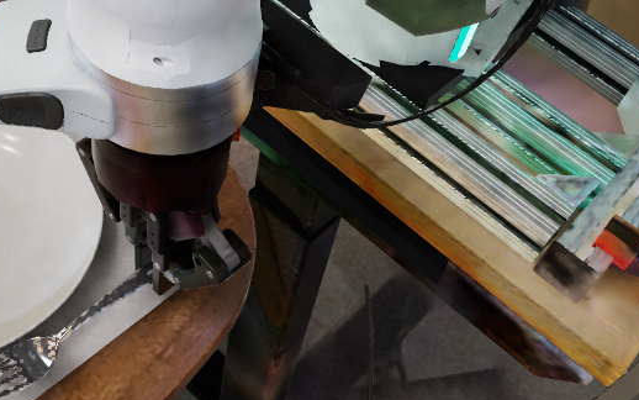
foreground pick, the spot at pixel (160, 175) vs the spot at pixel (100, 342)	spot at pixel (160, 175)
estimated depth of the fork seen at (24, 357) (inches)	19.1
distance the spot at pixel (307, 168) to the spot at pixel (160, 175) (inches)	10.6
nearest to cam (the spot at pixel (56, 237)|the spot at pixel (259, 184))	spot at pixel (56, 237)
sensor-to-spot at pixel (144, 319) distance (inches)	21.5
